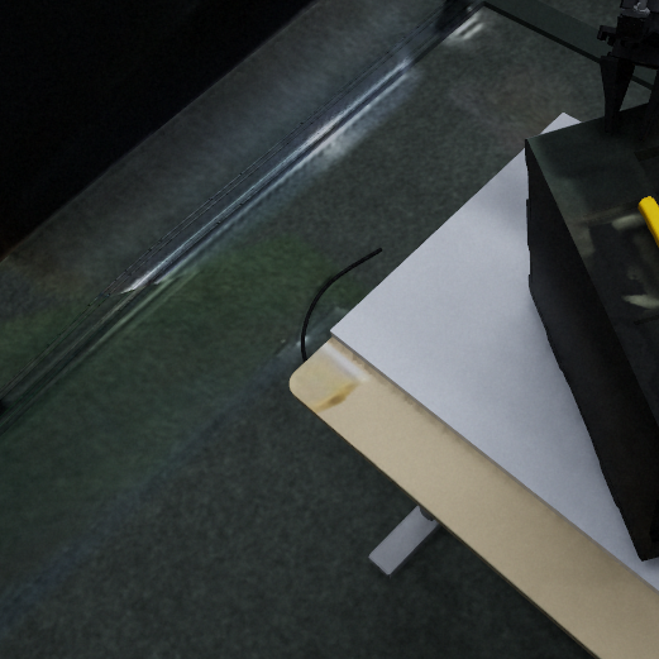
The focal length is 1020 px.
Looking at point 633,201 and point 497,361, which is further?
point 497,361

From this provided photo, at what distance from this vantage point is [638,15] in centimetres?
96.3

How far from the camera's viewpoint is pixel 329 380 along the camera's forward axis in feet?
4.53

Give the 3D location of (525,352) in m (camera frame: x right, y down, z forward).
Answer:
(0.255, 0.030, 1.332)

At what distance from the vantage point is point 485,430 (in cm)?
128.4

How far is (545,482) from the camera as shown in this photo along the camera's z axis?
123.4 centimetres

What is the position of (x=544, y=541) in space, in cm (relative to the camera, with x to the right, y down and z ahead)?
(25.4, 25.1, 121.2)

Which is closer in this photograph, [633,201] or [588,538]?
[633,201]

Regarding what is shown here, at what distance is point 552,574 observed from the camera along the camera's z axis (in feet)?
3.90

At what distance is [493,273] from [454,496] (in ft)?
1.06

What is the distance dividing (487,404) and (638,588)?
0.28m

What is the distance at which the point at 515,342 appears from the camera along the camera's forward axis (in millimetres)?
1343

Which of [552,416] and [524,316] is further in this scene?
[524,316]

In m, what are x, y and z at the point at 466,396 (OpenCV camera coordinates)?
(0.176, 0.086, 1.314)

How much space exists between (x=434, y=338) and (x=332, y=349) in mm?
143

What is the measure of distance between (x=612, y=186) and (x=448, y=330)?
1.217 feet

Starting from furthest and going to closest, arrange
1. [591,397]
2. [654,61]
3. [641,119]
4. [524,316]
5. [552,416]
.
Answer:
1. [524,316]
2. [552,416]
3. [591,397]
4. [641,119]
5. [654,61]

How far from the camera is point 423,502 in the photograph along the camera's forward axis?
126.4cm

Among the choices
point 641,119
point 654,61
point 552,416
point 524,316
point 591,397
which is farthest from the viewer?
point 524,316

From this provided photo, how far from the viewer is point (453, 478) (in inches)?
50.16

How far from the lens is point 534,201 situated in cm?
117.0

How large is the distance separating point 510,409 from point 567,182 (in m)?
0.34

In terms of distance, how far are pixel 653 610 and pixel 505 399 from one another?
0.30 metres
